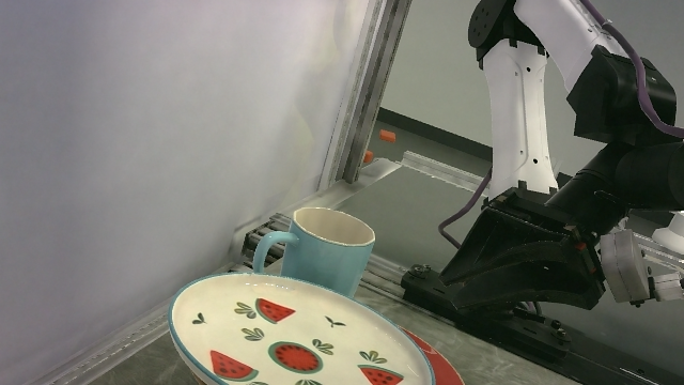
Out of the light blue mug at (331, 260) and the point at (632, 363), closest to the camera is the light blue mug at (331, 260).
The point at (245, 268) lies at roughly 81.6 centimetres from the camera.
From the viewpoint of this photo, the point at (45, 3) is 46.0 centimetres away.
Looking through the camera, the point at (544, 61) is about 84.4 centimetres away.
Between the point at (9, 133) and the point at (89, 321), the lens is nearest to the point at (9, 133).
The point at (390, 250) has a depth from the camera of 94.5 centimetres.
